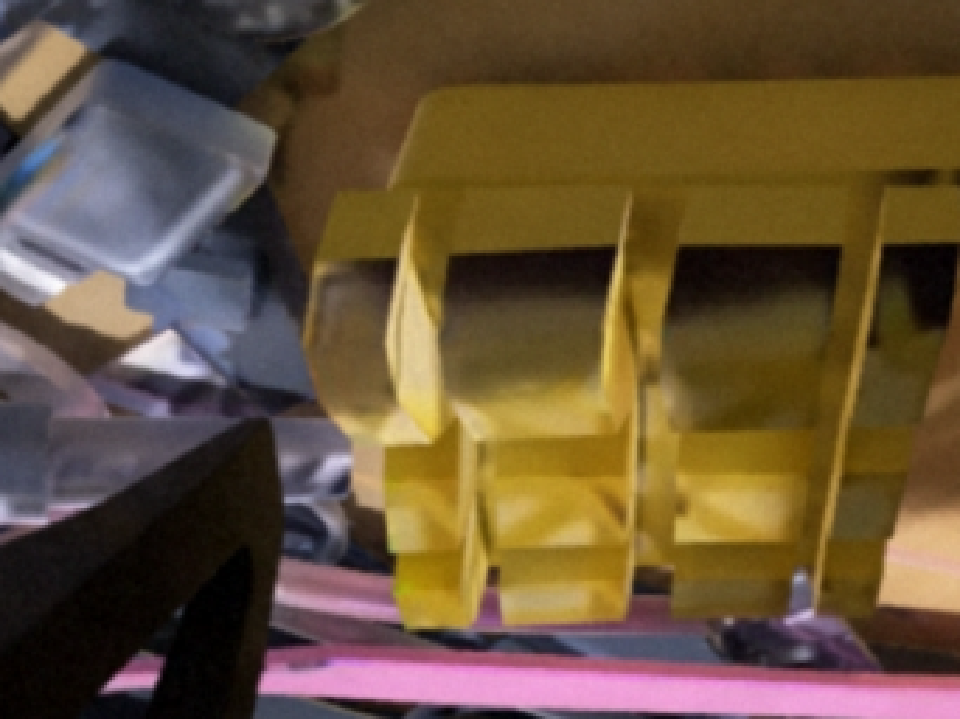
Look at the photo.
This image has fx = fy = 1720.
need width of the yellow compartment block at pixel column 557, row 315
I need it in centimeters. Answer in JSON.

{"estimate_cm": 5.8}

I want to know how far the translucent grey block at pixel column 108, row 178 is from the camera. I need it in centimeters. Answer in JSON.

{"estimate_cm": 16.4}

Tell me the width of the translucent grey block at pixel column 108, row 178 in the real world. I need it in centimeters. Answer in JSON.

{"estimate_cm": 1.9}

distance from the long pink strip at pixel column 576, row 689 to the yellow compartment block at pixel column 557, row 315 (centimeters)? Answer in JSON.

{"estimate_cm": 9.5}

Compare the depth of the long pink strip at pixel column 576, row 689 and the yellow compartment block at pixel column 557, row 315; which is closer to the camera? Answer in JSON.

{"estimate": "yellow compartment block"}

